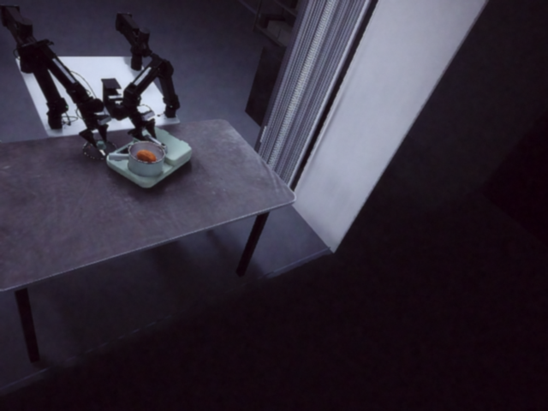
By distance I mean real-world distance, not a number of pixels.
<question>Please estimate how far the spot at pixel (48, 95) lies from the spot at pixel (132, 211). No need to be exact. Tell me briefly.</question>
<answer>Close to 2 ft.</answer>
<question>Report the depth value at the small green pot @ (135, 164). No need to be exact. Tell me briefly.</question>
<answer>6 ft.</answer>
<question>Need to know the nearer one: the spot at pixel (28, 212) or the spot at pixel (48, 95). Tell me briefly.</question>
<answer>The spot at pixel (28, 212) sits closer.</answer>
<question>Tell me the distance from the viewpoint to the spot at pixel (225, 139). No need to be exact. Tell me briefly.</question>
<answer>I'd say 8 ft.</answer>
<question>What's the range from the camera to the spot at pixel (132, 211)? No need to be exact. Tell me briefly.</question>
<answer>Estimated at 6 ft.</answer>
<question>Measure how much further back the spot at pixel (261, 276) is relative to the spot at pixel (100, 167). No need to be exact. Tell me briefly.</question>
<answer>By about 2 ft.</answer>
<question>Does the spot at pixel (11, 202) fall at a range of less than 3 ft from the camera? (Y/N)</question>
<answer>N</answer>
